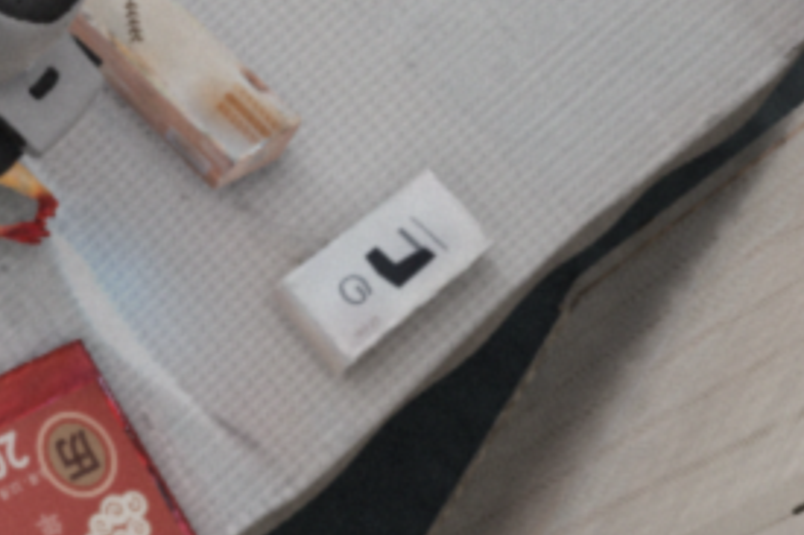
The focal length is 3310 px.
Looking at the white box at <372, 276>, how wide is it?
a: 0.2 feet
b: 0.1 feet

a: 0.2 feet

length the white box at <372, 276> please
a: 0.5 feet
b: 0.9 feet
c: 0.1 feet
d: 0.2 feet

a: 0.5 feet

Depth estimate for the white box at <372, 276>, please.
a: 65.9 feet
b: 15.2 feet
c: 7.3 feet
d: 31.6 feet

c: 7.3 feet

